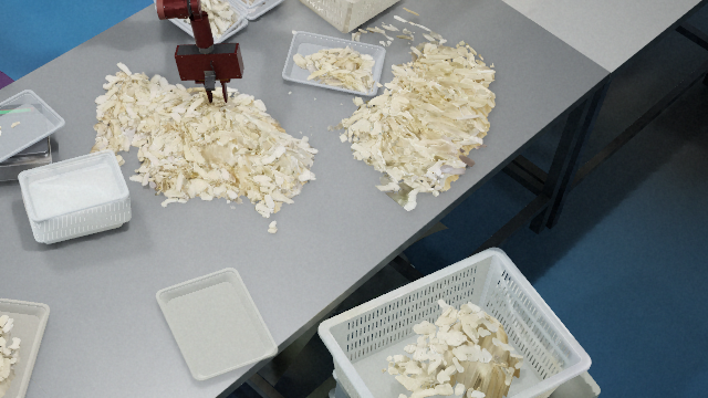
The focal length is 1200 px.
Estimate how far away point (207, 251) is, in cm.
296.0
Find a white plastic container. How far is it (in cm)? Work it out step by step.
Position in the image: (49, 196)
Edges: (24, 198), (121, 171)
Size in the image = √((121 - 24)² + (198 - 171)²) = 101 px
Real size ≈ 23.7 cm
Depth = focal length × real size / size in the image = 1200 × 23.7 / 101 = 281.6 cm
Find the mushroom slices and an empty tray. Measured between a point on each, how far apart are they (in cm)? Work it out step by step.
Mushroom slices: at (475, 351), depth ≈ 289.6 cm
Empty tray: at (220, 306), depth ≈ 285.8 cm
Offset across the image ≈ 62.0 cm
Depth offset = 289.6 - 285.8 = 3.8 cm
Straight-line distance = √(offset across the image² + depth offset²) = √(62.0² + 3.8²) = 62.1 cm
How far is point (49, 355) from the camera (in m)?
2.722
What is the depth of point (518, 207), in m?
4.167
